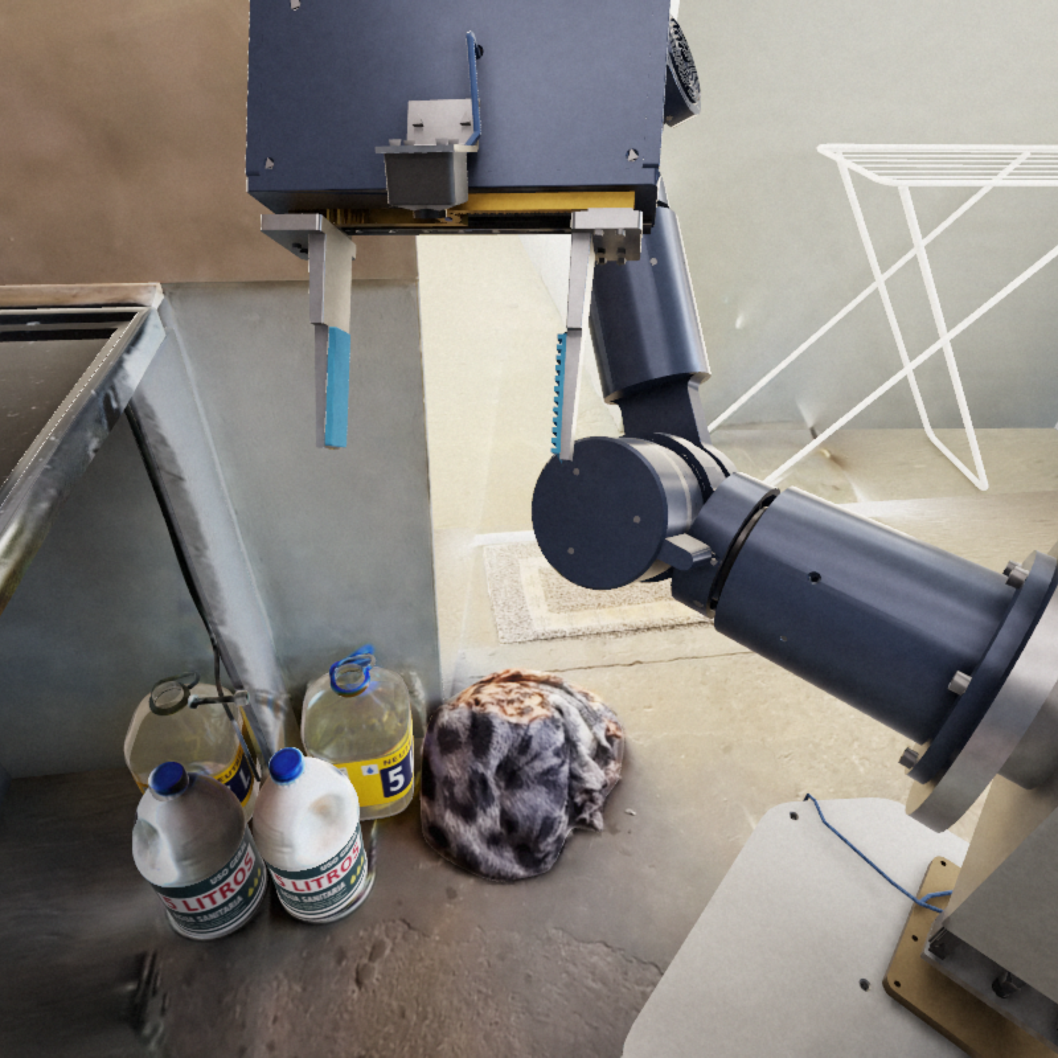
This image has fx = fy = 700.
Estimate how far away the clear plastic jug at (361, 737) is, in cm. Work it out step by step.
Actual size ≈ 18.1 cm
Opposite edges: (303, 742), (412, 733)
Apparent size = √((412 - 303)² + (742 - 733)²) = 109 px
Distance = focal length × actual size / apparent size = 700 × 18.1 / 109 = 116.2 cm
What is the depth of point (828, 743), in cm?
145.7
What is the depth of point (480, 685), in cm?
141.0
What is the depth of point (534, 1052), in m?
1.030
